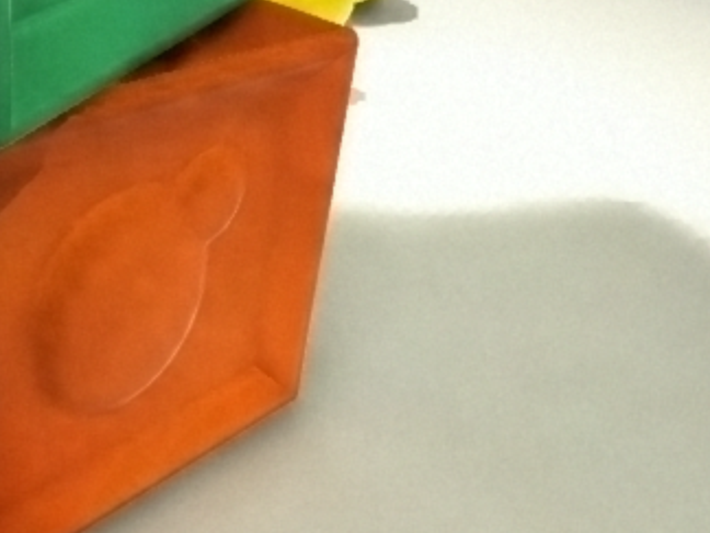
What's the z-distance of the point at <338, 141> from the camera? 9.7 centimetres
how far away is the point at <338, 141> from the point at <395, 281> 5.8 centimetres
camera to the point at <237, 264> distance pls 9.9 centimetres
Find the depth of the point at <200, 279>. 9.3 centimetres
Checking: how far is the point at <237, 264> from the point at <200, 279>? 0.7 centimetres
Compared with the point at <395, 281>, is the point at <388, 485> farther from the camera? no
